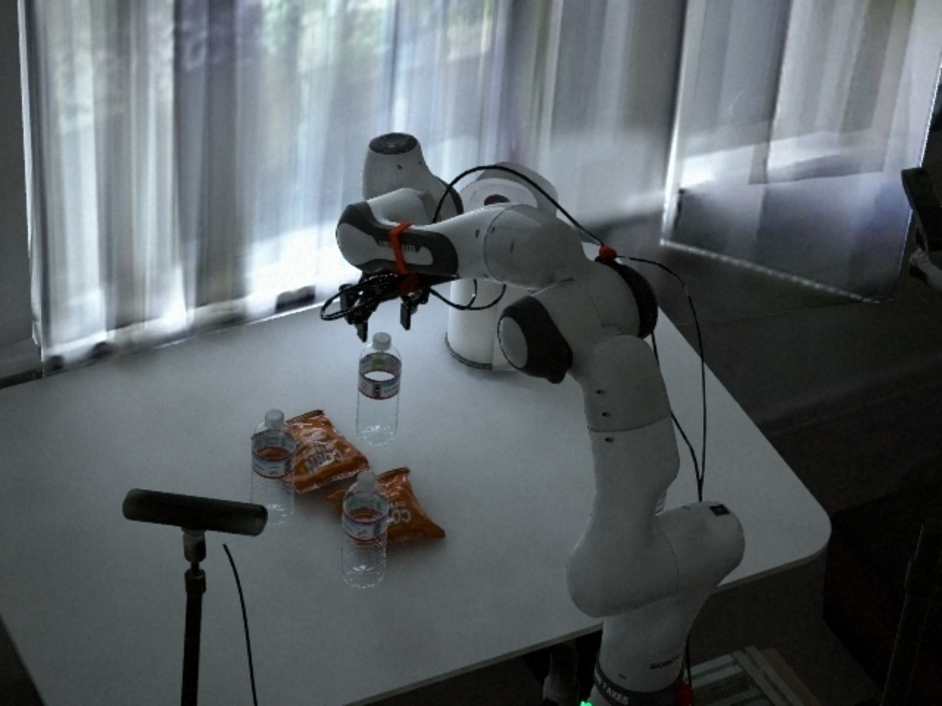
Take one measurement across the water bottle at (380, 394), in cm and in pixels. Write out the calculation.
Physical size: about 6.1 cm
Edges: (357, 393), (398, 396)
Size in pixels = sqrt((398 - 357)^2 + (396 - 393)^2) = 41 px
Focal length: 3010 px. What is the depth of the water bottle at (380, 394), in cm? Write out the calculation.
Depth = focal length * physical size / size in pixels = 3010 * 6.1 / 41 = 447.8 cm
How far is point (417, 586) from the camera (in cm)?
435.1
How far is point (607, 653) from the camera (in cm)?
400.5
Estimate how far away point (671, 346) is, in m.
4.79
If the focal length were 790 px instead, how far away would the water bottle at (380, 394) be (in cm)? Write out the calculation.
Depth = focal length * physical size / size in pixels = 790 * 6.1 / 41 = 117.5 cm
